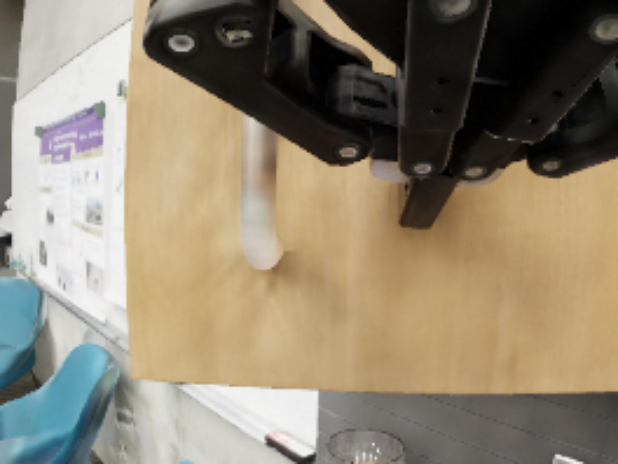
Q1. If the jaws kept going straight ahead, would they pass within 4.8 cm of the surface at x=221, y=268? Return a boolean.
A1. false

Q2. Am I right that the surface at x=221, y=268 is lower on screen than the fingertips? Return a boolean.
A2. True.

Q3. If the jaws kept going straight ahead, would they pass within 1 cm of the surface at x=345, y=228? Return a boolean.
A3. false

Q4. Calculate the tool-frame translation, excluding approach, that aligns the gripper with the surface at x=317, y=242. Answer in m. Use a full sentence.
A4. The sideways and vertical offset from the gripper's axis to the surface at x=317, y=242 is 0.03 m to the left and 0.01 m down.

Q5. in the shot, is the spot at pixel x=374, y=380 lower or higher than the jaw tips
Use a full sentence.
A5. The spot at pixel x=374, y=380 is lower in the shot.

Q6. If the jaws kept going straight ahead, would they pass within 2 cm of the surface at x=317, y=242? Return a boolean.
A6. false

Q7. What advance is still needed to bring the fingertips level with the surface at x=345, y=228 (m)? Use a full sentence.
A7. Looking down the gripper's axis, the fingertips are behind the surface at x=345, y=228 by 0.01 m.

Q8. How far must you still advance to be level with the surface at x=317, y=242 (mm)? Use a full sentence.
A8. The approach-axis offset between the TCP and the surface at x=317, y=242 is 12 mm.

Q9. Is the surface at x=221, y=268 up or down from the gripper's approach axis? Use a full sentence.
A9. For pointing at the surface at x=221, y=268, the required vertical shift in the tool frame is down.

